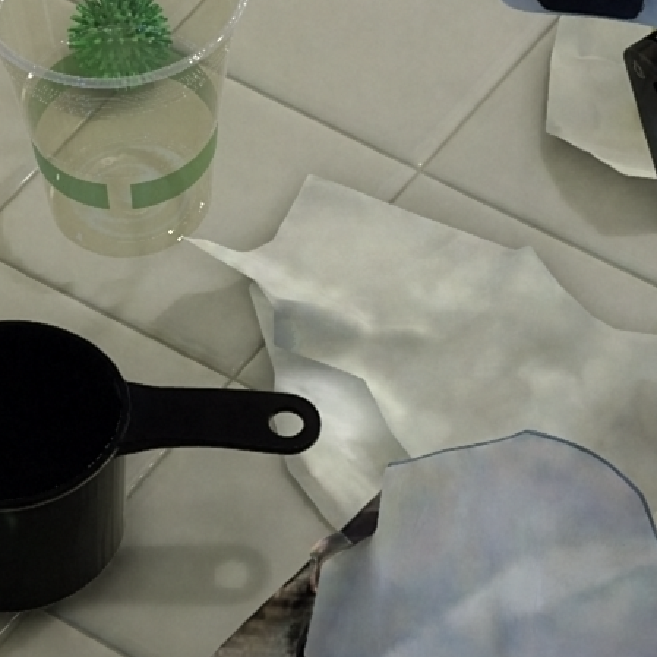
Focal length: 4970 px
the tissue located at (482,615) to the clear cup located at (122,166) dist ... 32 centimetres
farther object (the tissue located at (482,615) | the clear cup located at (122,166)) ... the clear cup
the black cup located at (29,407) camera depth ... 163 centimetres
the surface at (534,234) depth (from camera) ... 170 centimetres
the surface at (512,489) camera range ... 137 centimetres
point-to-point distance the surface at (536,381)–the black cup located at (29,407) ... 17 centimetres
depth to the surface at (366,141) ... 173 centimetres
